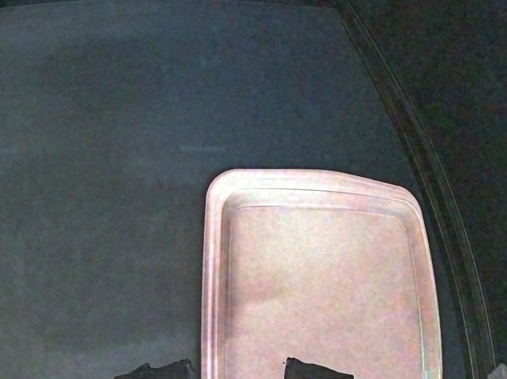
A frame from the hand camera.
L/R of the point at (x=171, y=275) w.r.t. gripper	left
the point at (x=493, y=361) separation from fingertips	21 centimetres
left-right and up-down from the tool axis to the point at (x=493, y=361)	19 centimetres right / 7 centimetres down
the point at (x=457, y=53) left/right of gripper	right
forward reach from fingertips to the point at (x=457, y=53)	11 centimetres
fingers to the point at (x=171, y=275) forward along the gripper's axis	6 centimetres
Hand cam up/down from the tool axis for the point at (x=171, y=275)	up
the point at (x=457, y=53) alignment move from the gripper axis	18 centimetres right / 16 centimetres up
